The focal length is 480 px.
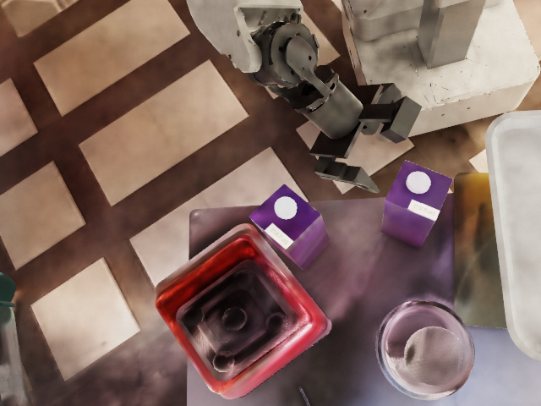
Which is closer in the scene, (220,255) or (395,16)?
(220,255)

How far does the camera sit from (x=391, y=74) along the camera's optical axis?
146.9 cm

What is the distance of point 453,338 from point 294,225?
308mm

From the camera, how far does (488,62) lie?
1.42 metres

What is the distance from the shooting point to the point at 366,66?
149.3 centimetres

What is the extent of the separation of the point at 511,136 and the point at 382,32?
881 millimetres

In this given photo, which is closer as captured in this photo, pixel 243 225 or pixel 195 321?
pixel 195 321

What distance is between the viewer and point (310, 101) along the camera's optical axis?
54.3 centimetres

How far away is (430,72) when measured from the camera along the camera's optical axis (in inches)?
57.14

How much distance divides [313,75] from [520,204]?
39.0 centimetres

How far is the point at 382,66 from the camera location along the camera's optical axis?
4.863ft

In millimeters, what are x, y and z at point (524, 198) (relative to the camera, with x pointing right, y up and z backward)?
(369, 7, -689)

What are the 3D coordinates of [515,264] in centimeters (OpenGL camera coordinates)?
(34.3, -8.6, -66.6)

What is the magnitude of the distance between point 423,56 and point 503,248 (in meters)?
0.96

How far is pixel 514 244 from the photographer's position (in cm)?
67.4

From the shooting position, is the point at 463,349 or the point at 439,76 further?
the point at 439,76

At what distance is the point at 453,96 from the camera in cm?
141.4

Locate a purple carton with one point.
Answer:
(416,209)
